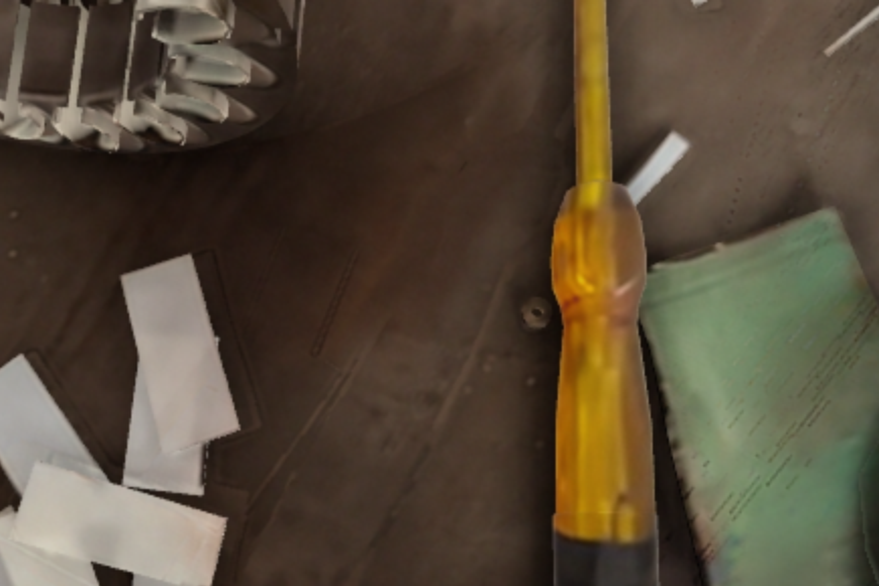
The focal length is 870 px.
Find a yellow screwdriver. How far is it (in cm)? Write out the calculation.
Pixel: (591, 522)
Opposite edges: (559, 382), (644, 381)
Size in pixels = √((644 − 559)² + (382 − 381)²) = 85 px
Real size ≈ 1.5 cm
Depth = focal length × real size / size in pixels = 870 × 1.5 / 85 = 15.4 cm
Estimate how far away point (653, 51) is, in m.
0.175
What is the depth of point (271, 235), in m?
0.172
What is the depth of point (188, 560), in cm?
15.9
